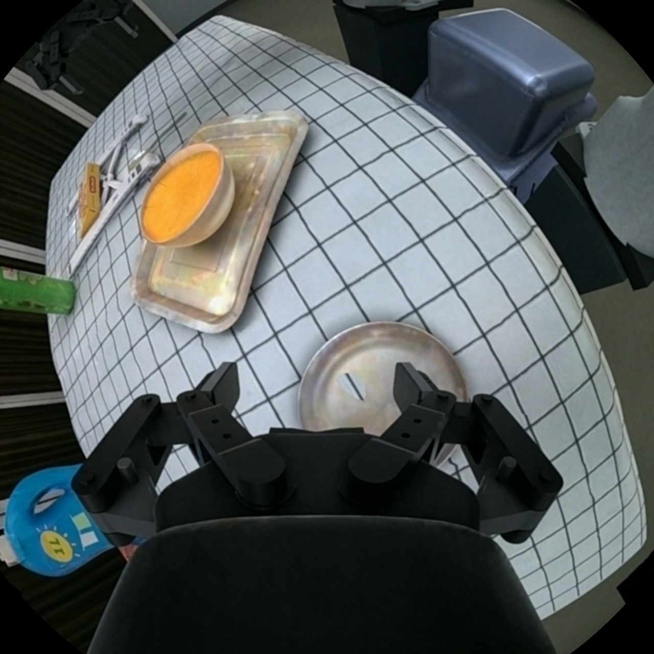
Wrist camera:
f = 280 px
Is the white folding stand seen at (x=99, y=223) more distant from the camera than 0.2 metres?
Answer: Yes
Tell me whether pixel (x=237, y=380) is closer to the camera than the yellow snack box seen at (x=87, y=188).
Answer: Yes
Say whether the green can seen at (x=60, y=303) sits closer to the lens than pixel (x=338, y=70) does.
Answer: No
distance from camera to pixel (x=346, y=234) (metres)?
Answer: Around 0.240 metres
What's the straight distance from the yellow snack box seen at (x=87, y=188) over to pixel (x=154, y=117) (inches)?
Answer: Around 7.0 inches
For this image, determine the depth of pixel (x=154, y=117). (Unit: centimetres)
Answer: Around 34.6 centimetres
